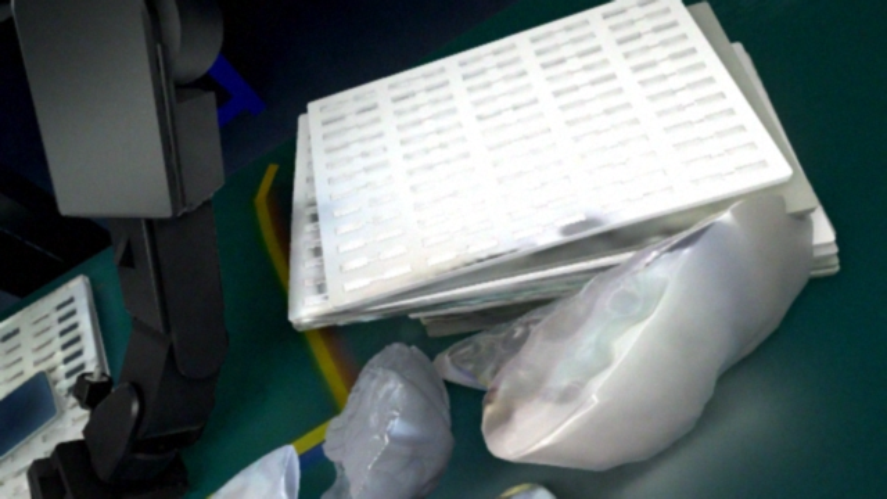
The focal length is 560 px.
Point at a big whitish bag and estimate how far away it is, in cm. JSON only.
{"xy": [628, 349], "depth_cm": 33.8}
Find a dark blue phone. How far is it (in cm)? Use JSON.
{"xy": [22, 413], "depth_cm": 62.7}
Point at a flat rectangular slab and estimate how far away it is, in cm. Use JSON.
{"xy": [433, 329], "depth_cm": 57.9}
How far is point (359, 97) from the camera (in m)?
0.602
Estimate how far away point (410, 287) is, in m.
0.482
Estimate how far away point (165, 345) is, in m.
0.451
